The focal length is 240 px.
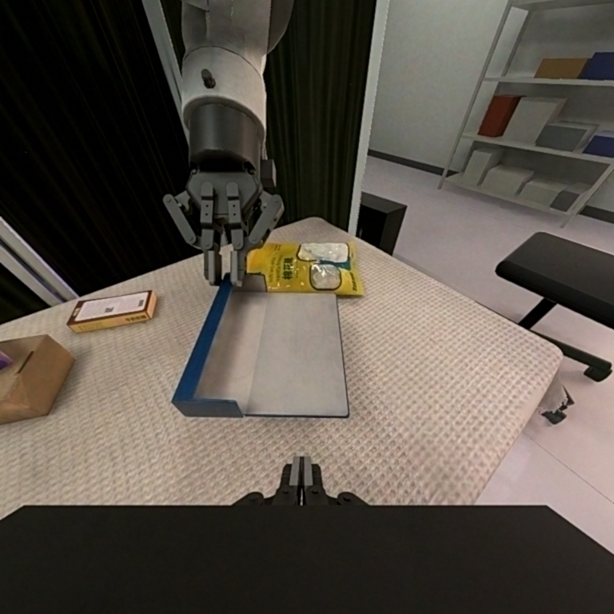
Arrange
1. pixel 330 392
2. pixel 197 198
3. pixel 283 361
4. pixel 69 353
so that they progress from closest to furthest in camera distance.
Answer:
pixel 330 392
pixel 283 361
pixel 197 198
pixel 69 353

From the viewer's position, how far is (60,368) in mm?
316

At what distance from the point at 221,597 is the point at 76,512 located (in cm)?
3.1

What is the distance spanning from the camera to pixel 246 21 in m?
0.210

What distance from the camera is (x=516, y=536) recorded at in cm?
3.4

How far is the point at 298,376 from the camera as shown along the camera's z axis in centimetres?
22.2

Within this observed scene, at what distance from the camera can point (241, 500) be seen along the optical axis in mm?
132

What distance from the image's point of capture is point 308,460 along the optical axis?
0.175 metres

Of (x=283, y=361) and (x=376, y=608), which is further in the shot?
(x=283, y=361)

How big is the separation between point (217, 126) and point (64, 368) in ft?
1.209

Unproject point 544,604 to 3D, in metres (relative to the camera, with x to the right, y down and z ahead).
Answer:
(0.026, 0.033, 0.026)

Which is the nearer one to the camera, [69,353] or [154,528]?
[154,528]

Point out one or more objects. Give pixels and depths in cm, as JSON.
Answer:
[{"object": "open tray", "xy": [261, 356], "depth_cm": 23.7}, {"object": "brown cardboard box", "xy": [32, 399], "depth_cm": 27.4}]

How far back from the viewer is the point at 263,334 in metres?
0.256

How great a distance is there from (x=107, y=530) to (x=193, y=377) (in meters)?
0.165

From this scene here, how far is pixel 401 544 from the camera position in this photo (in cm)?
3.3

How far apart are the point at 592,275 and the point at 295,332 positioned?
1.217m

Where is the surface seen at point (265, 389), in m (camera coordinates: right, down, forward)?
(-0.037, 0.075, 0.212)
